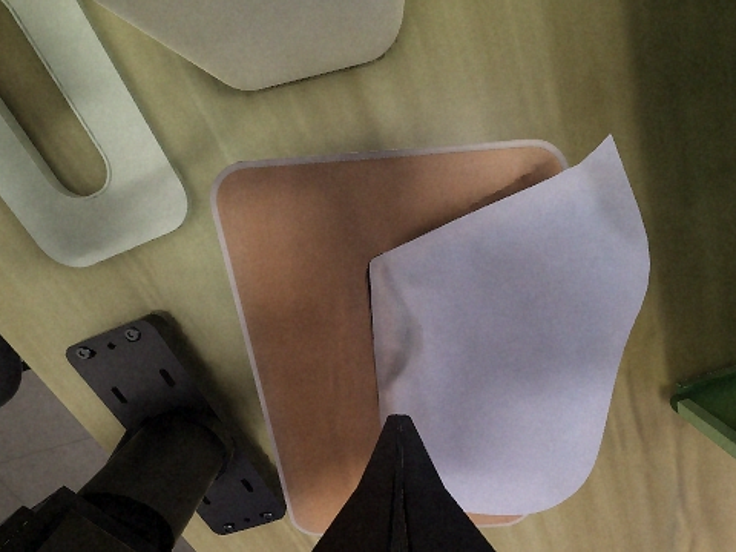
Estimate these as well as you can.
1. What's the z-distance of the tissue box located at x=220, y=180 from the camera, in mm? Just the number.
98
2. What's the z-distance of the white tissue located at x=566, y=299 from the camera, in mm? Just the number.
82
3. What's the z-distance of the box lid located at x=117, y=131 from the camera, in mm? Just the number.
175
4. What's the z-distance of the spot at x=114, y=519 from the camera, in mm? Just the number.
161
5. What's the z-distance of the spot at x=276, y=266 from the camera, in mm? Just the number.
106
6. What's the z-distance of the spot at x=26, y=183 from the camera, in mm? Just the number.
189
